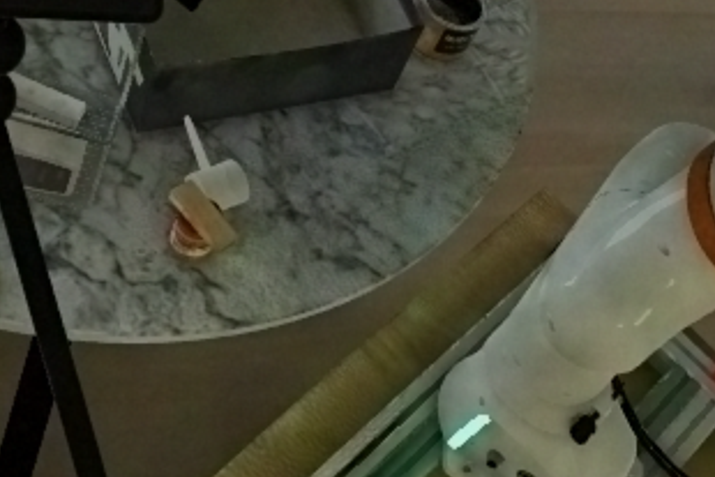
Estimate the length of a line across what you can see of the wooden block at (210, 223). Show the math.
Physical size ~ 7.7 cm
Opposite edges: (179, 187), (229, 246)
Size in pixels = sqrt((229 - 179)**2 + (246 - 187)**2) = 77 px
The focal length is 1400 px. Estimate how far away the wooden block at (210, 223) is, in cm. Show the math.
Distance = focal length * physical size / size in pixels = 1400 * 7.7 / 77 = 140.0 cm
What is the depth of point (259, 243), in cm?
142.8
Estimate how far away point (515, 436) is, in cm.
130.5
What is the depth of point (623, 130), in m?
2.755
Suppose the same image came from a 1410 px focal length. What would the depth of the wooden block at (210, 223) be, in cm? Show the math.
Distance = focal length * physical size / size in pixels = 1410 * 7.7 / 77 = 141.0 cm
